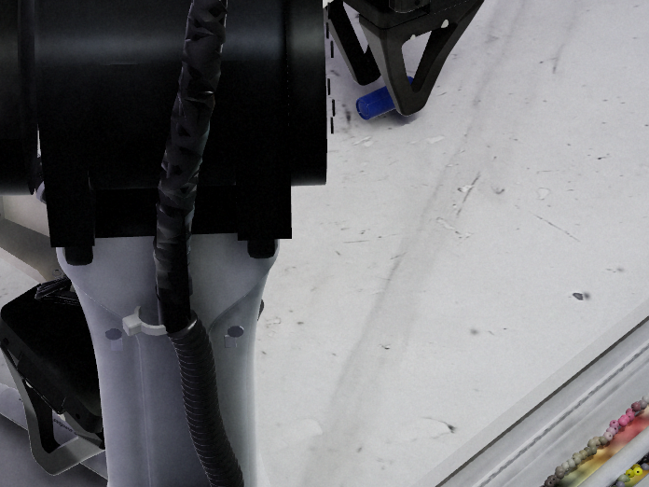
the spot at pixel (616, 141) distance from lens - 1.337 meters
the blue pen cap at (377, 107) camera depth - 1.346 meters
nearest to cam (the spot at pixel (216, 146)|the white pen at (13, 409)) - the spot at pixel (216, 146)
